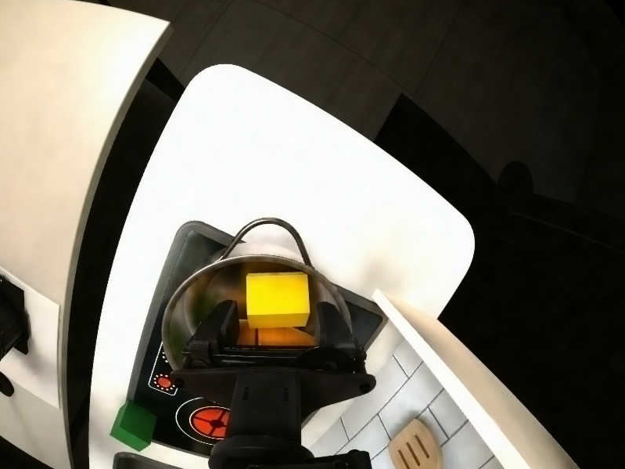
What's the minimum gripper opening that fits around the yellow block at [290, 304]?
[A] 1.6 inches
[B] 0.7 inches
A

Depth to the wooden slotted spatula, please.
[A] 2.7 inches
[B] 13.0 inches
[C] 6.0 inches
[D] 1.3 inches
C

